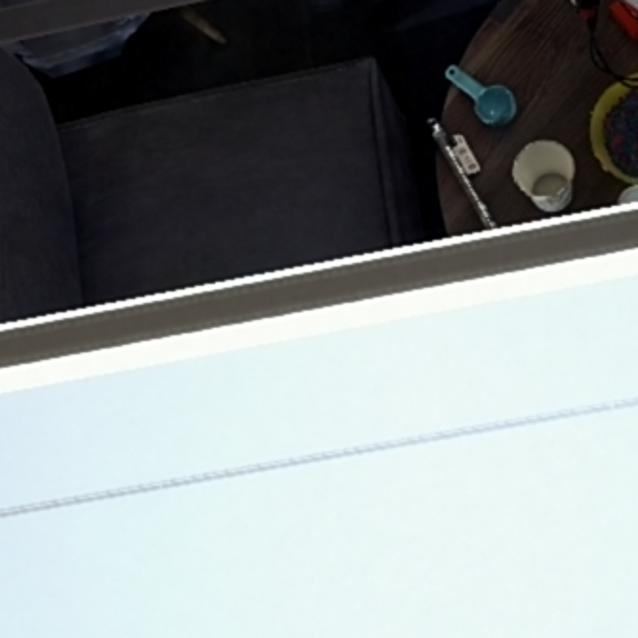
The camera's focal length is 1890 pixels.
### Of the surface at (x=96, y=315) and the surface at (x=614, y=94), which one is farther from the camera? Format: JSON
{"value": "surface at (x=614, y=94)"}

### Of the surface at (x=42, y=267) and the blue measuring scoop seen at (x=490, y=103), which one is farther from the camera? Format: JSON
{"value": "surface at (x=42, y=267)"}

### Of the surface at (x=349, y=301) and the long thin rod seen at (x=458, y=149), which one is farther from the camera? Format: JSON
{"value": "long thin rod seen at (x=458, y=149)"}

